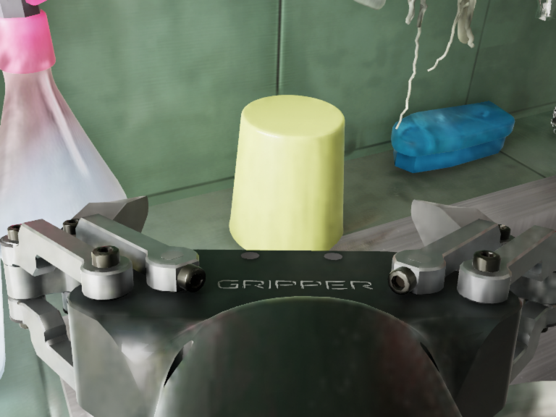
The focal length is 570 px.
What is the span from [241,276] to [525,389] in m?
0.256

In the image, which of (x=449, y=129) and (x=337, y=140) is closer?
(x=337, y=140)

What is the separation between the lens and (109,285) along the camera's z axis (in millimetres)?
110

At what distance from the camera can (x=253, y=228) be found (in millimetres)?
369

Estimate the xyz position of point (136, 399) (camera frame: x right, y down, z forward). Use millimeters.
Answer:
(-26, 35, 103)

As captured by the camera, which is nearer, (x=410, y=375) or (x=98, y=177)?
(x=410, y=375)

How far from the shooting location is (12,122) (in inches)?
11.89

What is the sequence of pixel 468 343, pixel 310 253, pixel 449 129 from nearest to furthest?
pixel 468 343, pixel 310 253, pixel 449 129

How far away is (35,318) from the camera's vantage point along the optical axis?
0.464ft

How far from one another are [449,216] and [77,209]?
22.1cm

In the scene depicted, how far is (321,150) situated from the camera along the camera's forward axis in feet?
1.116

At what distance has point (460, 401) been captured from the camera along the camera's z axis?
0.344 ft

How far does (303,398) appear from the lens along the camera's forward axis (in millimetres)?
64

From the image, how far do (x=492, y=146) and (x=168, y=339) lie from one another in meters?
0.463

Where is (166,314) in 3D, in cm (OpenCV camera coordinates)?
(-2.1, 2.0, 10.7)

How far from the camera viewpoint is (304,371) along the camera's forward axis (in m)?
0.069

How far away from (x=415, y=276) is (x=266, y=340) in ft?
0.158
